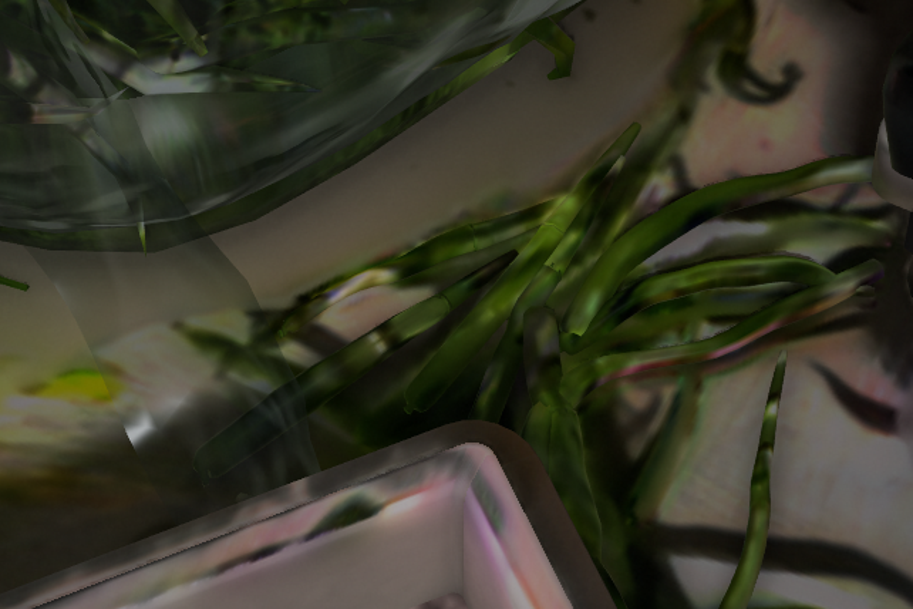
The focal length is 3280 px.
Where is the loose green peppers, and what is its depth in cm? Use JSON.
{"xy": [777, 319], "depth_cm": 127.5}
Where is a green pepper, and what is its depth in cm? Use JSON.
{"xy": [619, 265], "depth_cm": 127.9}
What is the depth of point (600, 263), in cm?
128.0
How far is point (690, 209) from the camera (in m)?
1.299
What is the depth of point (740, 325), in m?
1.274
